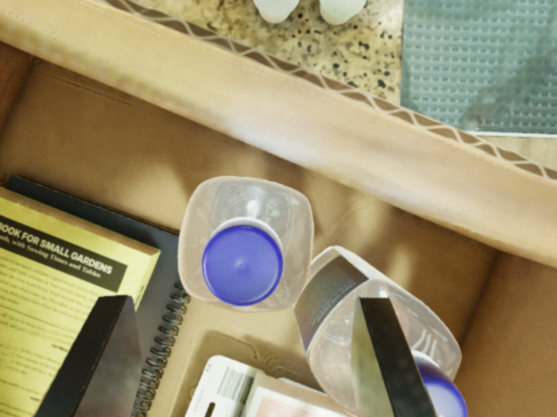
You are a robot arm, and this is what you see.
Question: What's the straight distance from the retail package @ <228, 373> over to point <48, 261>?
Answer: roughly 0.146 metres

Question: How far is the spiral notebook @ <166, 300> from where the picture was taken?
Answer: roughly 0.319 metres

Question: Work out how far the retail package @ <228, 373> is from the camera's viewpoint.
Answer: roughly 0.314 metres

Question: Range to point <463, 163>?
Answer: roughly 0.088 metres

Question: Between point <366, 348> and point <426, 14>, which is nearer the lens?
Answer: point <366, 348>

Question: Depth reading at point <205, 257>?
Answer: roughly 0.151 metres

